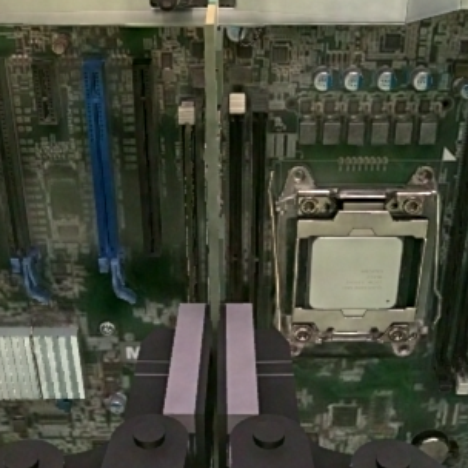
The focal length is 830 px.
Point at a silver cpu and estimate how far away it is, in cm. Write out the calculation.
Position in the image: (351, 280)
Edges: (306, 269), (399, 275)
Apparent size = √((399 - 306)² + (275 - 269)²) = 93 px
Actual size ≈ 4.4 cm
Distance = focal length · actual size / apparent size = 830 · 4.4 / 93 = 39.3 cm
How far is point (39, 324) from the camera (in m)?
0.414
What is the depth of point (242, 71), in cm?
34.4
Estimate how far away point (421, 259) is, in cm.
38.8
